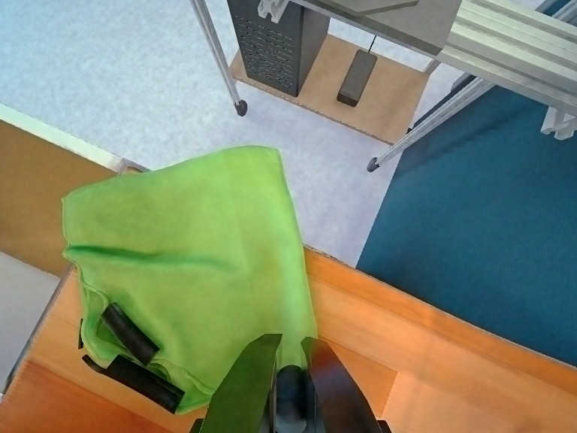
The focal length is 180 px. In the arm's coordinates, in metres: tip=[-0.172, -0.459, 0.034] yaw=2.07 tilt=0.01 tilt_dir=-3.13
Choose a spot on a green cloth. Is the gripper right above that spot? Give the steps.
Green cloth: at (222, 243)
Where the gripper would land: (289, 341)
Offset right in the picture ≈ -0.040 m
Offset up in the picture ≈ 0.057 m
Picture right, in the arm's axes = (cos(yaw), sin(yaw)) = (cos(2.07), sin(2.07)) = (-0.479, 0.878)
Picture up, in the arm's axes = (-sin(yaw), cos(yaw)) = (-0.878, -0.479)
Move = offset right × picture right + offset up × picture up = -0.040 × (-0.479, 0.878) + 0.057 × (-0.878, -0.479) = (-0.031, -0.062) m
Target = tip + move = (-0.172, -0.459) + (-0.031, -0.062) = (-0.203, -0.521) m
Distance to move = √((-0.031)² + (-0.062)²) = 0.069 m
Lined up (within 0.02 m)? 0.069 ≥ 0.02, so no
